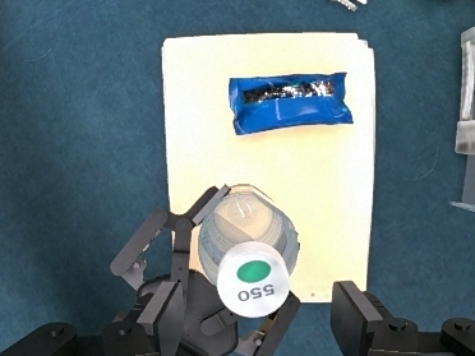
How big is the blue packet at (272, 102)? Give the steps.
Physical size ≈ 12.3 cm
Edge pixels: (230, 107), (346, 94)
Apparent size = √((346 − 230)² + (107 − 94)²) = 117 px
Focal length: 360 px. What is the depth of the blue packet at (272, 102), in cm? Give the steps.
Depth = focal length × physical size ÷ apparent size = 360 × 12.3 ÷ 117 = 37.8 cm
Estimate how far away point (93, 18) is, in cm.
37.2
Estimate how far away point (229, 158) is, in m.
0.369
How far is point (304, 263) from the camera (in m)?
0.369
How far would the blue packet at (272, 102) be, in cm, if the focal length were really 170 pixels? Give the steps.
Depth = focal length × physical size ÷ apparent size = 170 × 12.3 ÷ 117 = 17.9 cm
